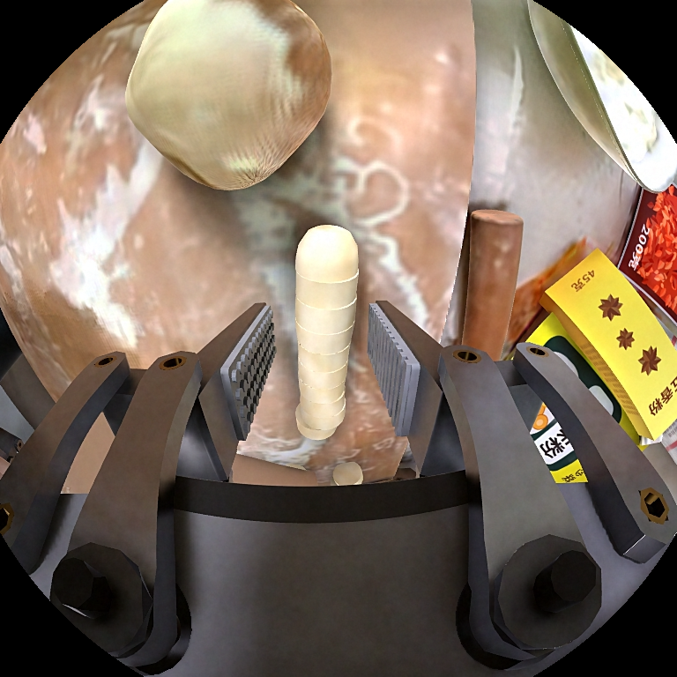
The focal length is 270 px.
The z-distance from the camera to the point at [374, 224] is 11 cm.
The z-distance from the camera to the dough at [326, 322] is 10 cm.
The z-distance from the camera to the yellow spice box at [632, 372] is 10 cm.
